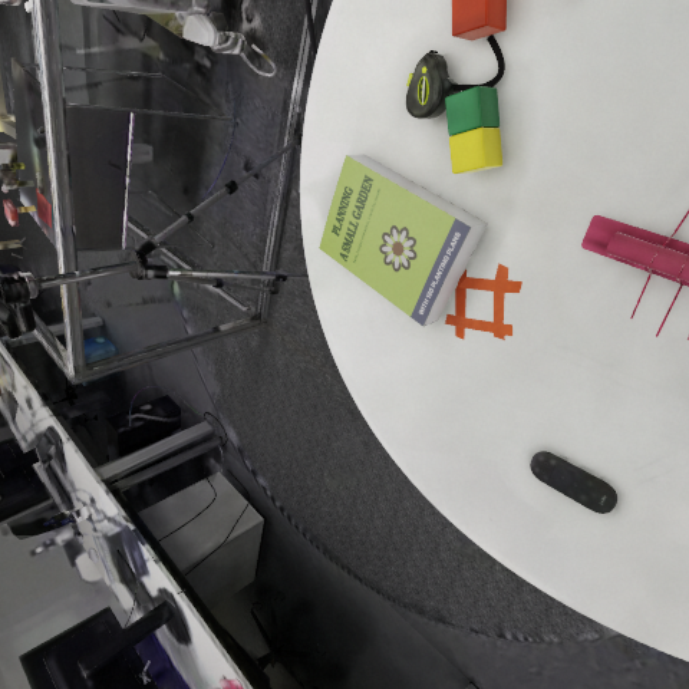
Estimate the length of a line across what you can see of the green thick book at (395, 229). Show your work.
Real size ≈ 18.1 cm
Opposite edges: (366, 283), (420, 186)
Apparent size = sqrt((420 - 366)^2 + (283 - 186)^2) = 111 px
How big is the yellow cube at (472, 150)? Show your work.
Real size ≈ 6.6 cm
Opposite edges: (450, 153), (500, 148)
Apparent size = sqrt((500 - 450)^2 + (153 - 148)^2) = 50 px
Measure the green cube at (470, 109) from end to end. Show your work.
Real size ≈ 6.6 cm
Opposite edges: (446, 114), (497, 104)
Apparent size = sqrt((497 - 446)^2 + (114 - 104)^2) = 52 px
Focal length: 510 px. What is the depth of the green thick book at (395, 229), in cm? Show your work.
Depth = focal length * real size / apparent size = 510 * 18.1 / 111 = 83.2 cm
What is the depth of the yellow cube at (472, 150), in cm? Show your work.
Depth = focal length * real size / apparent size = 510 * 6.6 / 50 = 67.3 cm
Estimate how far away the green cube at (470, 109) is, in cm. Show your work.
Depth = focal length * real size / apparent size = 510 * 6.6 / 52 = 64.7 cm
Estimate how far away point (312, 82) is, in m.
0.91
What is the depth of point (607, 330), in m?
0.66
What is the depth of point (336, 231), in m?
0.90
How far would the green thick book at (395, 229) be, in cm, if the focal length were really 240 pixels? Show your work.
Depth = focal length * real size / apparent size = 240 * 18.1 / 111 = 39.1 cm
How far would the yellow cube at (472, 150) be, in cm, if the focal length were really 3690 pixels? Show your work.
Depth = focal length * real size / apparent size = 3690 * 6.6 / 50 = 487.1 cm
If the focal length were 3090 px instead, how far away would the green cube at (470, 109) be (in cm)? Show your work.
Depth = focal length * real size / apparent size = 3090 * 6.6 / 52 = 392.2 cm
